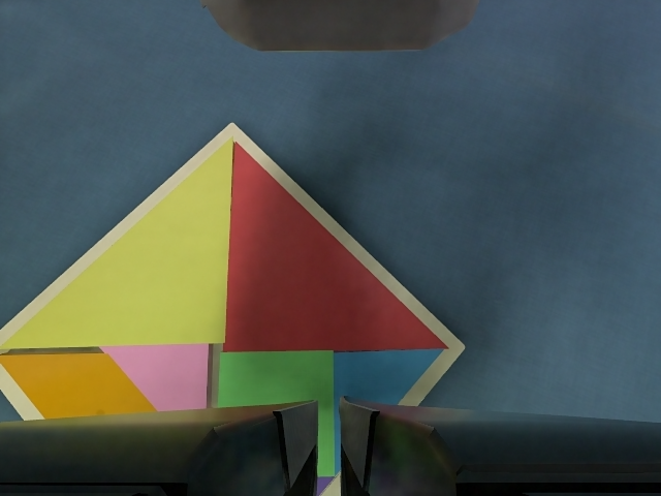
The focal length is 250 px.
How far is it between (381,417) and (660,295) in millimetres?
154

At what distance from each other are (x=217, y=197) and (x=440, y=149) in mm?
101

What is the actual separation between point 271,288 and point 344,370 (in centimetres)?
4.2

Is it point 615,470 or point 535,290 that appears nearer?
point 615,470

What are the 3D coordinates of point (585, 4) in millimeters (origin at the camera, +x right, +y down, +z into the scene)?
(130, -124, 125)

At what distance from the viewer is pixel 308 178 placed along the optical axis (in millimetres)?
111

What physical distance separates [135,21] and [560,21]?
0.212 m

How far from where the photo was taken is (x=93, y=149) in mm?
112

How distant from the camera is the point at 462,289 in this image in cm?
10.4

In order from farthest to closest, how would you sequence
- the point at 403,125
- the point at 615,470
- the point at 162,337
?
1. the point at 403,125
2. the point at 162,337
3. the point at 615,470

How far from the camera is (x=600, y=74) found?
0.120m

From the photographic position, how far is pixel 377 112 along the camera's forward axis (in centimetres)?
11.6

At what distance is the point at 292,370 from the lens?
92 mm

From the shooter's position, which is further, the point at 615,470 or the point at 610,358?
the point at 610,358

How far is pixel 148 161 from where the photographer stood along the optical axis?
112mm

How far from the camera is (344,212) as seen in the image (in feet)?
0.356

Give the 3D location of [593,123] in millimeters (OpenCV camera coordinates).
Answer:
(124, -59, 116)

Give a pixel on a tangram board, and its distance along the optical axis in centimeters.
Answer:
[447, 336], 9.4 centimeters
